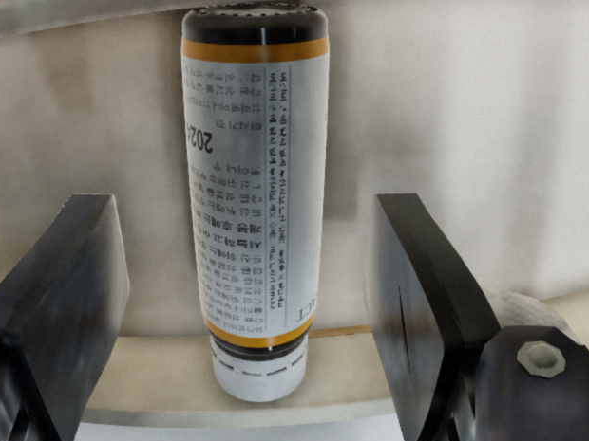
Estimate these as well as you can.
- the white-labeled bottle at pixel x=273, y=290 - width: 0.9 in
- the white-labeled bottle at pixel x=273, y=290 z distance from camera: 3.2 in
